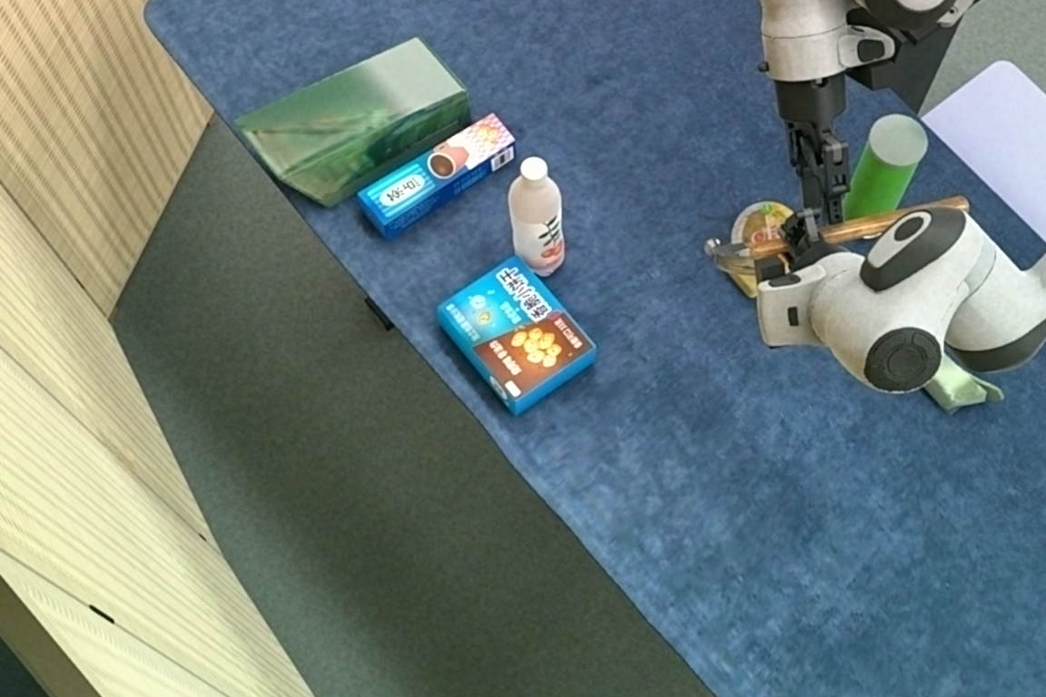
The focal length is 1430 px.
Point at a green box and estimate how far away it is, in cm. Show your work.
Position in the image: (337, 160)
Opposite edges: (270, 169), (460, 81)
Size in the image = √((460 − 270)² + (169 − 81)²) = 209 px
Actual size ≈ 27.3 cm
Distance from the camera = focal length × actual size / size in the image = 1430 × 27.3 / 209 = 186.8 cm
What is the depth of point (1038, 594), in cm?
172.2
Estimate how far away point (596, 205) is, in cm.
191.1
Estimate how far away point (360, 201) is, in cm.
187.6
